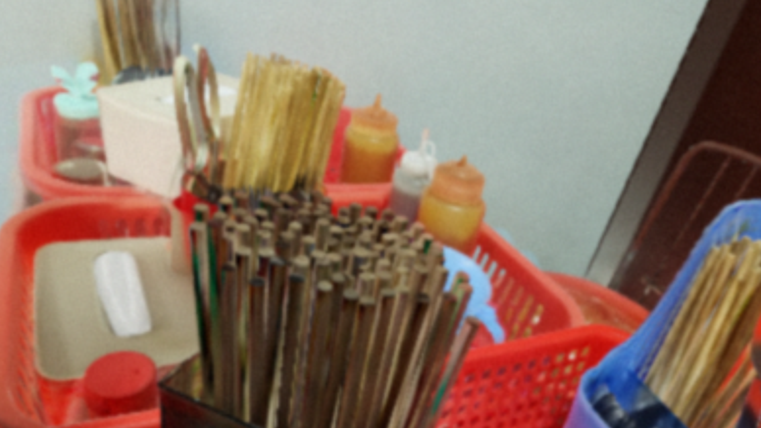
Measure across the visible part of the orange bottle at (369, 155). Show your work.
Real span ≈ 6.8 cm
Edge pixels: (341, 152), (396, 159)
Apparent span = √((396 - 341)² + (159 - 152)²) = 55 px
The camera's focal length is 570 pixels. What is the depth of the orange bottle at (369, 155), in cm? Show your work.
Depth = focal length · real span / apparent span = 570 · 6.8 / 55 = 70.5 cm
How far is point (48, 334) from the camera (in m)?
0.390
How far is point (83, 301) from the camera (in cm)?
41.9
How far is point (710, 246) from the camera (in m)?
0.328
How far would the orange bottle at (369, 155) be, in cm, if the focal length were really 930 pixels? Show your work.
Depth = focal length · real span / apparent span = 930 · 6.8 / 55 = 115.0 cm
